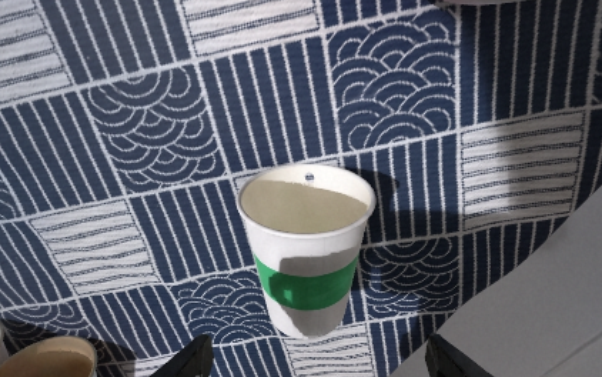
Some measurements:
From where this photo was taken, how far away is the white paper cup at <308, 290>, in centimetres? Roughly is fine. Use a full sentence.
The white paper cup at <308, 290> lies at roughly 17 cm from the camera.
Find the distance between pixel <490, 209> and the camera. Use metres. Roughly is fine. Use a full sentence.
From the lens, pixel <490, 209> is about 0.21 m away.
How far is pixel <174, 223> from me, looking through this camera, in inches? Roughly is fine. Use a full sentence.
In this image, the depth of pixel <174, 223> is roughly 9 in.
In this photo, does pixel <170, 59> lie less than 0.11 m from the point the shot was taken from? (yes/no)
No
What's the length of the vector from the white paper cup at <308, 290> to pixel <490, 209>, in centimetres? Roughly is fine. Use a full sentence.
The distance of the white paper cup at <308, 290> from pixel <490, 209> is about 14 cm.
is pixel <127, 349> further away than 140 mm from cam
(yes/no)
Yes
